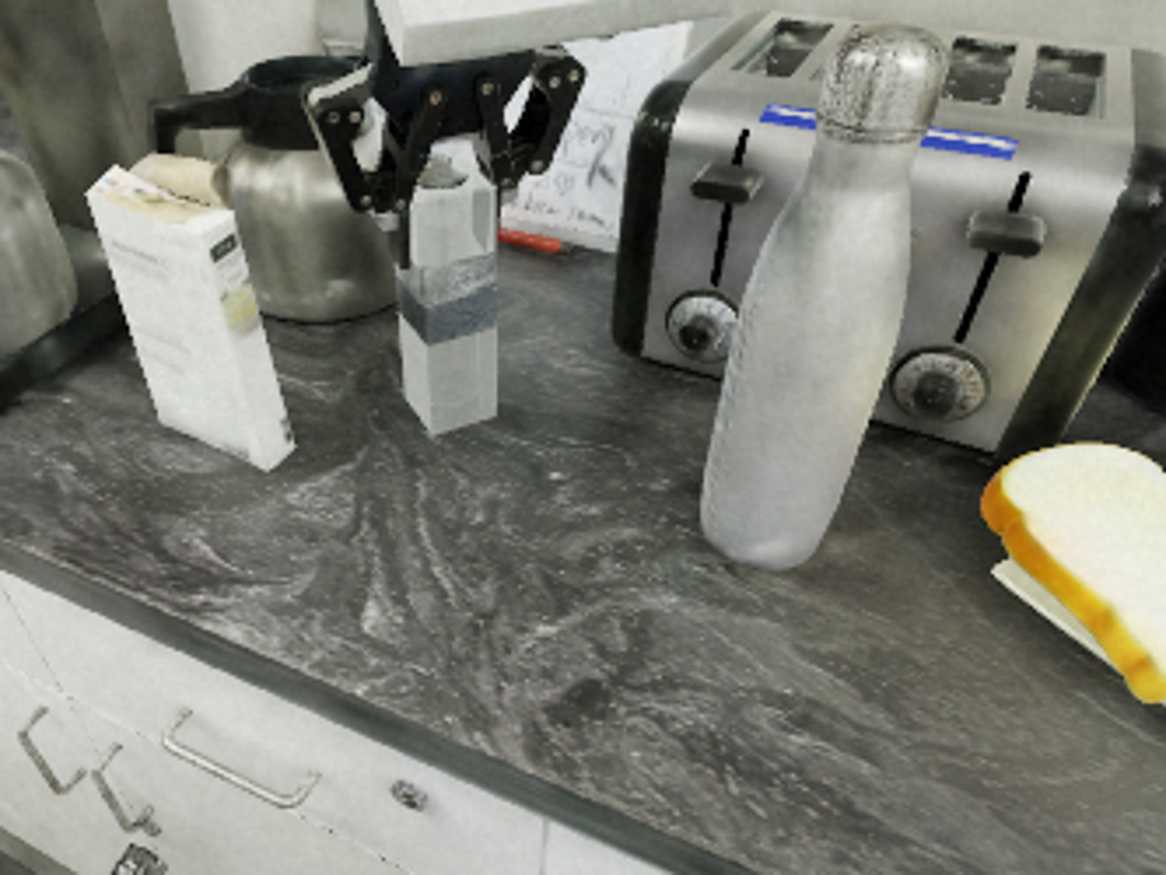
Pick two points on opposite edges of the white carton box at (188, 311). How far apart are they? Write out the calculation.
Physical size ≈ 17.9 cm
Edge pixels: (149, 154), (223, 447)
Size in pixels = √((223 − 149)² + (447 − 154)²) = 302 px
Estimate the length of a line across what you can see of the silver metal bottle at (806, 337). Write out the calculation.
Physical size ≈ 6.8 cm
Edge pixels: (735, 319), (889, 358)
Size in pixels = √((889 − 735)² + (358 − 319)²) = 159 px
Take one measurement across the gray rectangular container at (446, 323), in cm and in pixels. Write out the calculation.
Physical size ≈ 16.3 cm
Edge pixels: (446, 154), (446, 430)
Size in pixels = 430 − 154 = 276 px
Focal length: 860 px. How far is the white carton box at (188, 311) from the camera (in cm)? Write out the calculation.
Distance = focal length × physical size ÷ size in pixels = 860 × 17.9 ÷ 302 = 51.0 cm
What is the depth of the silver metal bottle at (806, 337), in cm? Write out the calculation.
Distance = focal length × physical size ÷ size in pixels = 860 × 6.8 ÷ 159 = 36.8 cm
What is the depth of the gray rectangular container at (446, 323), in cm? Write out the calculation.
Distance = focal length × physical size ÷ size in pixels = 860 × 16.3 ÷ 276 = 50.8 cm
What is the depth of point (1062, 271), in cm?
44.0
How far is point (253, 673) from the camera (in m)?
0.458
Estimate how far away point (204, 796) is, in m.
0.661
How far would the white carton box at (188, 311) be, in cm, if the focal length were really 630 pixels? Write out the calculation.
Distance = focal length × physical size ÷ size in pixels = 630 × 17.9 ÷ 302 = 37.3 cm
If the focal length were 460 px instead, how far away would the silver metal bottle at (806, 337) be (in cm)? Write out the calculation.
Distance = focal length × physical size ÷ size in pixels = 460 × 6.8 ÷ 159 = 19.7 cm
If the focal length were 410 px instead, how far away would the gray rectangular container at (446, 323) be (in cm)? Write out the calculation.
Distance = focal length × physical size ÷ size in pixels = 410 × 16.3 ÷ 276 = 24.2 cm
